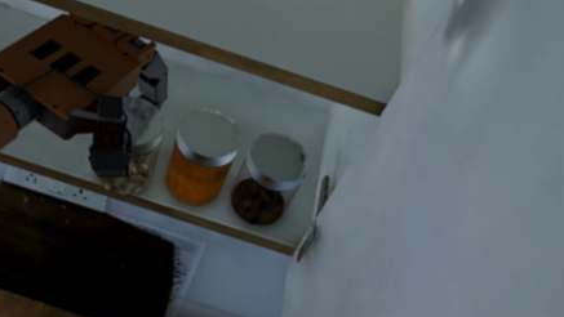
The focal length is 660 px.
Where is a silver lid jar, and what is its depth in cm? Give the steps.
Location: (270, 206)
Endpoints: (233, 185), (286, 211)
Size in pixels = √((286 - 233)² + (211 - 185)²) = 59 px
Physical size ≈ 8.0 cm
Depth = focal length × physical size / size in pixels = 660 × 8.0 / 59 = 89.5 cm
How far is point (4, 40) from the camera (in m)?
1.022
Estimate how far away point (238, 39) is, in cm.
71.3
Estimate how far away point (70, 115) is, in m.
0.659
